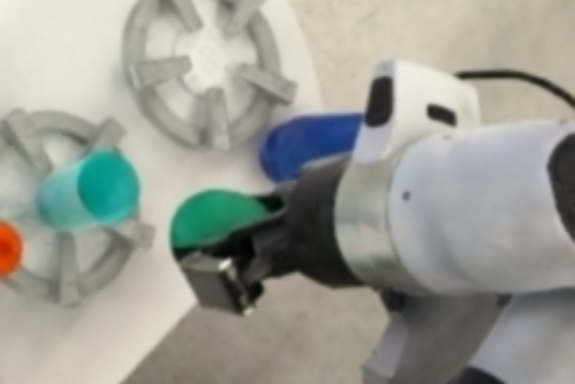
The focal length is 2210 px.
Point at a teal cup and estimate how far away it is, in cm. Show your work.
Location: (81, 183)
Endpoints: (72, 164), (101, 223)
Span in pixels = sqrt((101 - 72)^2 + (223 - 164)^2) = 66 px
True span: about 4.4 cm
Distance = focal length * true span / span in pixels = 2210 * 4.4 / 66 = 147.3 cm
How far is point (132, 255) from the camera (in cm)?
155.1
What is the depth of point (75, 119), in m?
1.538
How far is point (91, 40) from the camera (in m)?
1.576
